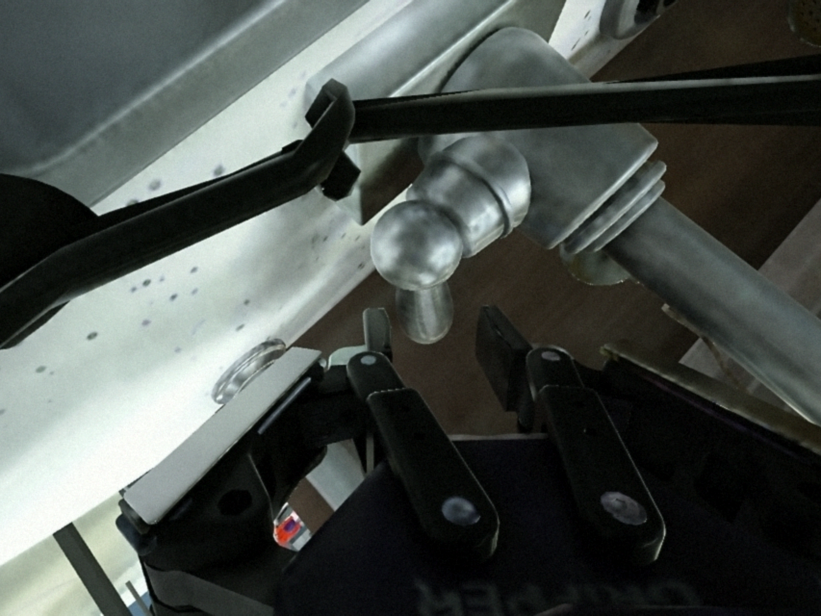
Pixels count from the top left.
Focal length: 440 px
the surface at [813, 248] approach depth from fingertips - 3 inches
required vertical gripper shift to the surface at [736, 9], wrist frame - 6 inches up
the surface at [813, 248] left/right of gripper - Right
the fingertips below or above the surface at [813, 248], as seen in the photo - Below
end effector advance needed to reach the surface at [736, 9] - 9 inches
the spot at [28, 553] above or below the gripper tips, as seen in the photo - Below
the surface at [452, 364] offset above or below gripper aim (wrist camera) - 2 inches down
